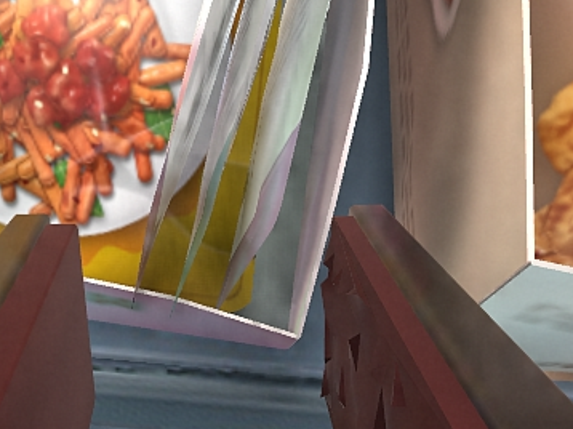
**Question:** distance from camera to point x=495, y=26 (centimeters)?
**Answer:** ~14 centimeters

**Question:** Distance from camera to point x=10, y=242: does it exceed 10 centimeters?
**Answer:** nope

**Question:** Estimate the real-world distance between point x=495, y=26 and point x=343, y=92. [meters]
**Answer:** ~0.04 meters

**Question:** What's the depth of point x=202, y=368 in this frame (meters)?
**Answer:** ~0.20 meters

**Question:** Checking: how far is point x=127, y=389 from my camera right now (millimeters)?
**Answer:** ~205 millimeters

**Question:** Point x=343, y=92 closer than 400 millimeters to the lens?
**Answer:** yep

